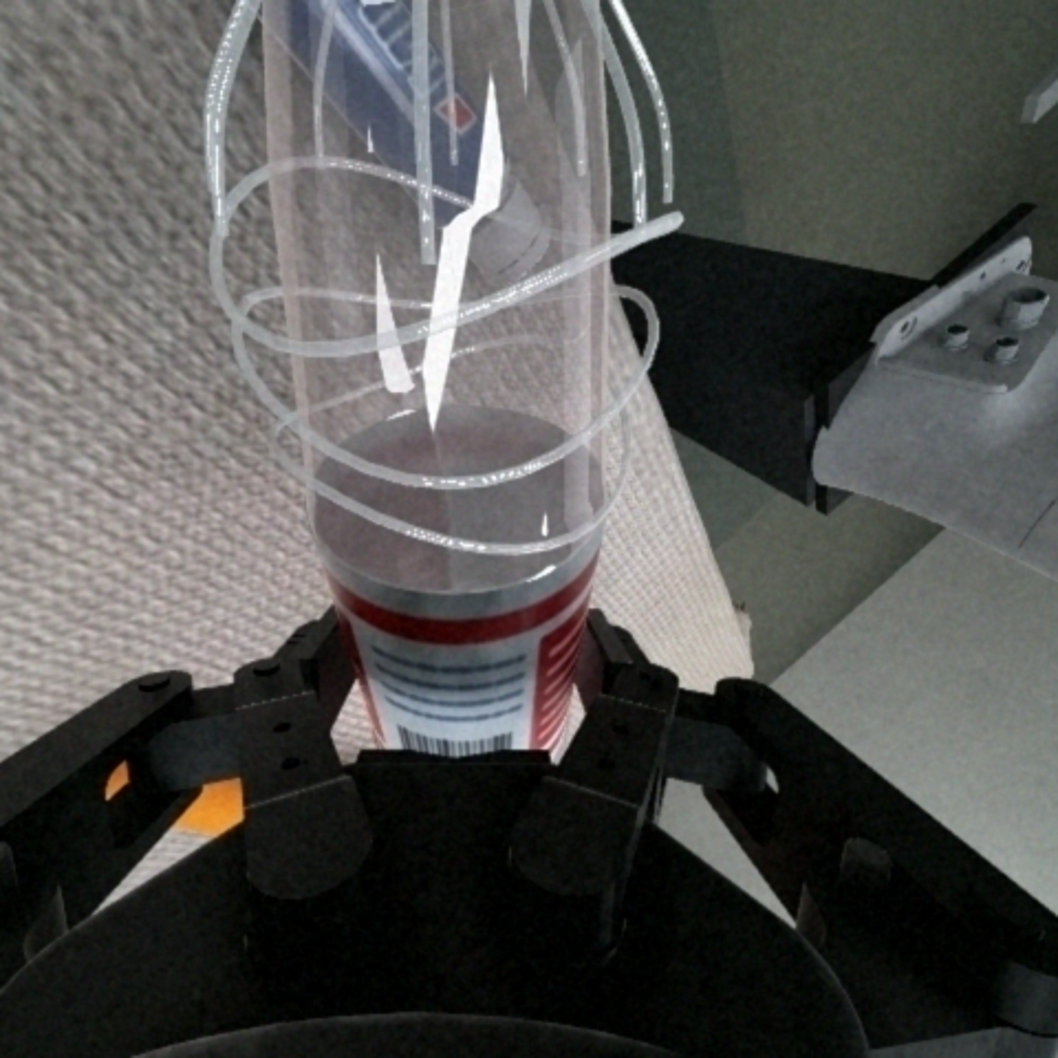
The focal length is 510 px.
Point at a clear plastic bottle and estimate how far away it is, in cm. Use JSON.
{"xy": [488, 393], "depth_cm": 6.6}
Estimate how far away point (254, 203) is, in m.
0.17
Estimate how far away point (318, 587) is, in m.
0.26
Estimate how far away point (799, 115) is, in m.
1.08
